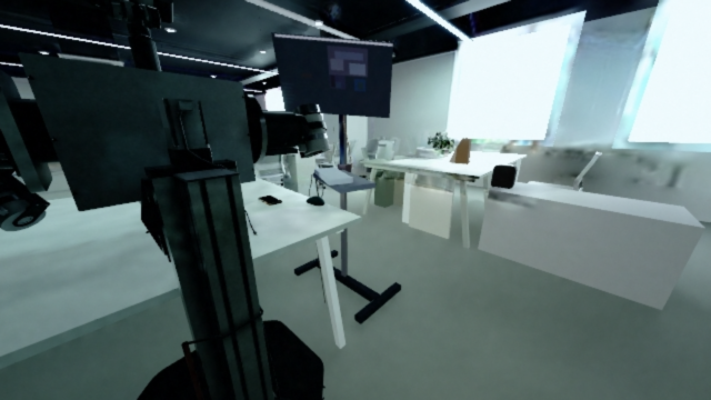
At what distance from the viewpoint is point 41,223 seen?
96.4 cm

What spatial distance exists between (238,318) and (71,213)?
4.124ft

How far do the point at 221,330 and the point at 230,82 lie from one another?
0.55 m

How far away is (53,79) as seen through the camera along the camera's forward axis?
36.8cm

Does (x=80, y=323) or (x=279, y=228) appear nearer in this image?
(x=80, y=323)

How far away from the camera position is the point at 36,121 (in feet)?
1.25

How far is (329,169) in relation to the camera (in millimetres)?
1326

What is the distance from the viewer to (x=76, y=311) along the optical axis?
502mm

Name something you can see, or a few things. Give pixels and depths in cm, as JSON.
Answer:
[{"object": "light grey slab", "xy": [331, 173], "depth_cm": 121.7}]

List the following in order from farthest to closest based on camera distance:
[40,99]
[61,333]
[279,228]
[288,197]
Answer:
[288,197]
[279,228]
[61,333]
[40,99]

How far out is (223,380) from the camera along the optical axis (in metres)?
0.55

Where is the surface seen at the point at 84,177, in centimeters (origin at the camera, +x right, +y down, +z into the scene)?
(-48.2, -4.1, 41.2)

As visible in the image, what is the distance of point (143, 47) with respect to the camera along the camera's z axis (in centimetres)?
47.8

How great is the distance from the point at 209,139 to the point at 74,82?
208 mm

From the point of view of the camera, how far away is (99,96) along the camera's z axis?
0.41 metres

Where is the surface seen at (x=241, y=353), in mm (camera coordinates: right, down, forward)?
(-240, 325, 488)

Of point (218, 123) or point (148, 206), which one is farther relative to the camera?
point (218, 123)
